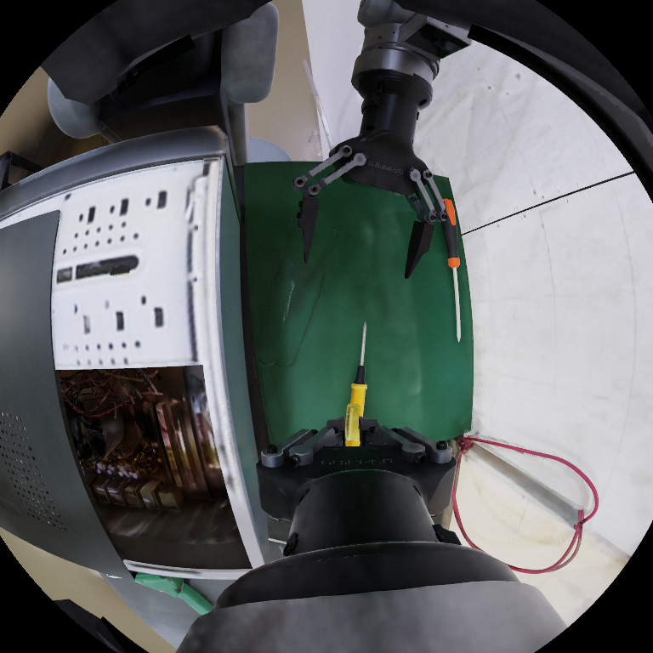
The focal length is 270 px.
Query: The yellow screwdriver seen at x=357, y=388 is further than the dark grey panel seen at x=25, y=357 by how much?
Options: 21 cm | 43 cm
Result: 21 cm
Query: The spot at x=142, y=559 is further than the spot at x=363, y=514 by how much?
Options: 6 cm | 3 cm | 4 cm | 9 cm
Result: 9 cm
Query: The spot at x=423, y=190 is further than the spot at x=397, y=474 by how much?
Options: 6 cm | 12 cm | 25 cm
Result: 12 cm
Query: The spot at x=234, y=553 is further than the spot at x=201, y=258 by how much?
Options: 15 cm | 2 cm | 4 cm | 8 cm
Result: 4 cm
